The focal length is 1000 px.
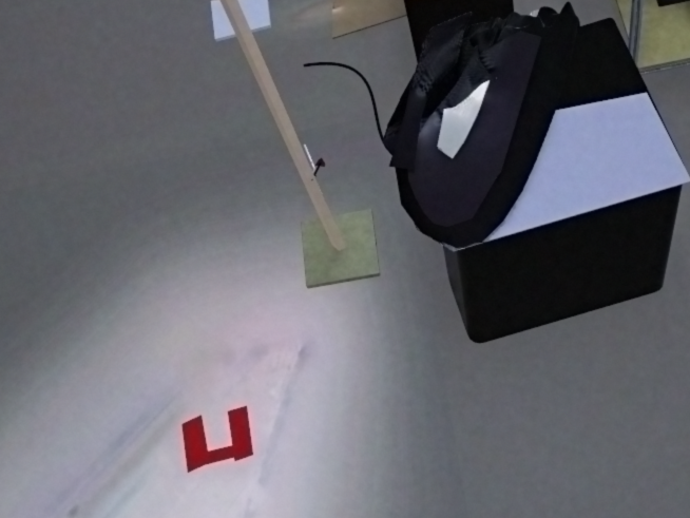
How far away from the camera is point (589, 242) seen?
195.3cm

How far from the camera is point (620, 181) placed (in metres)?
1.836

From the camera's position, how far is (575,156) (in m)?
1.878

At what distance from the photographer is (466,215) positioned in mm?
1841

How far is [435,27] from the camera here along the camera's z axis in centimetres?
199.7

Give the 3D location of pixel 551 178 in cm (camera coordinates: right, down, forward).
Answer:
(38.7, -15.0, 186.7)

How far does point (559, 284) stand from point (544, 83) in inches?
16.86

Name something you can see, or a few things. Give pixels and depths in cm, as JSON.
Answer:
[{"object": "large black bin", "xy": [607, 255], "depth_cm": 202.4}]

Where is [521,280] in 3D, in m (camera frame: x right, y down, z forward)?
(0.360, 0.043, 2.033)

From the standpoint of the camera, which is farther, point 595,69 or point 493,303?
point 493,303

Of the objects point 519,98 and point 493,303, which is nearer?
point 519,98

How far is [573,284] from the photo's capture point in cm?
210.7

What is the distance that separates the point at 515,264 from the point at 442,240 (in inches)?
7.94

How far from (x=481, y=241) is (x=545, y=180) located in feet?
0.571

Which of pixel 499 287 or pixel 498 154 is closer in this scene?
pixel 498 154

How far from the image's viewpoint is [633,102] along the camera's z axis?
1.906 meters

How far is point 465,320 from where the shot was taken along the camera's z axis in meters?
2.212

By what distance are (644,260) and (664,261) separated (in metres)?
0.061
